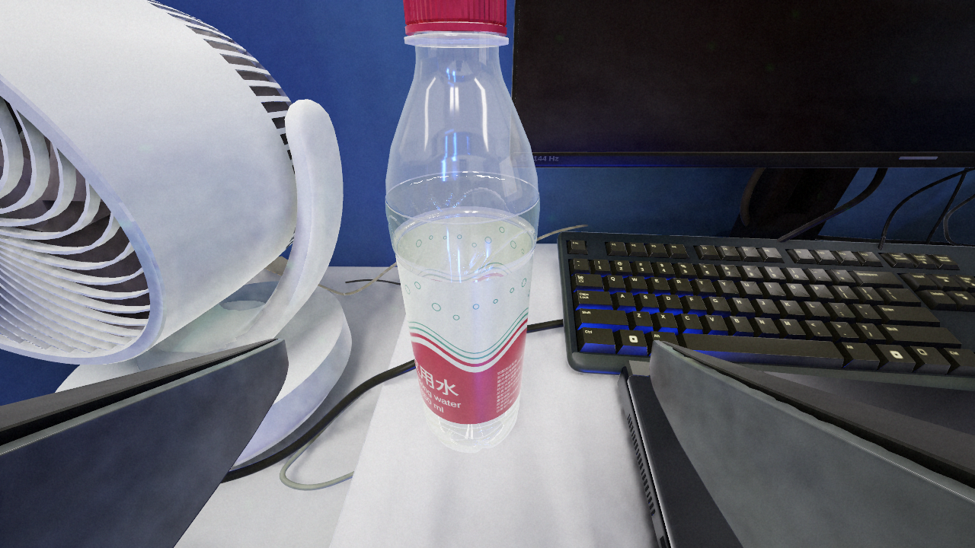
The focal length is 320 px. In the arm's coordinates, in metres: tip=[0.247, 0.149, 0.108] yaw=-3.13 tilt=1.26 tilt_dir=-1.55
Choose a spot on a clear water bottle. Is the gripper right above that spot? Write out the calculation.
Clear water bottle: pixel (442, 256)
Spot straight below the gripper: below the image
Error right in the image ≈ -0.011 m
Error up in the image ≈ 0.046 m
Image right, in the arm's axes = (cos(yaw), sin(yaw)) = (cos(-3.13), sin(-3.13)) = (-1.000, -0.012)
Image up, in the arm's axes = (-sin(yaw), cos(yaw)) = (0.012, -1.000)
Move = error right · image right + error up · image up = -0.011 · (-1.000, -0.012) + 0.046 · (0.012, -1.000) = (0.012, -0.046) m
New position = tip + move = (0.247, 0.149) + (0.012, -0.046) = (0.259, 0.103) m
Length of the move = √(0.012² + (-0.046)²) = 0.048 m
Lined up (within 0.02 m)? 0.048 ≥ 0.02, so no
